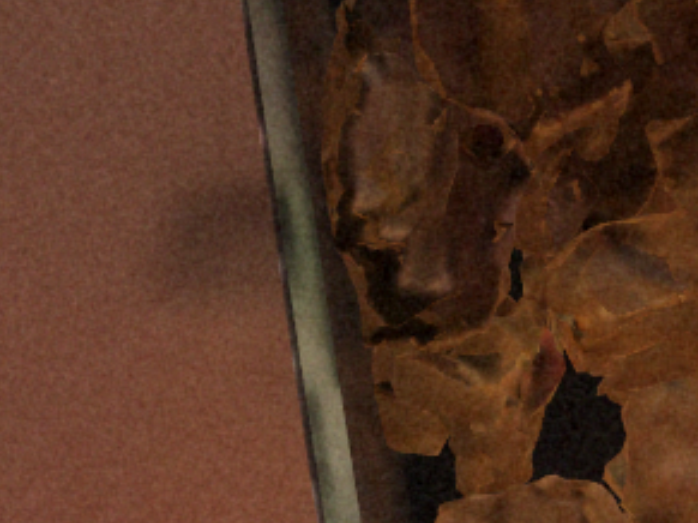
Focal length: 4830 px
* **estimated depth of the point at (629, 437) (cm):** 165
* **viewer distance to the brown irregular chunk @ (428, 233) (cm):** 165
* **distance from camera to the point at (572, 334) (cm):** 169
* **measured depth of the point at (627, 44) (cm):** 172
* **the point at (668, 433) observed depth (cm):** 165
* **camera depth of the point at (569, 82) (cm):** 169
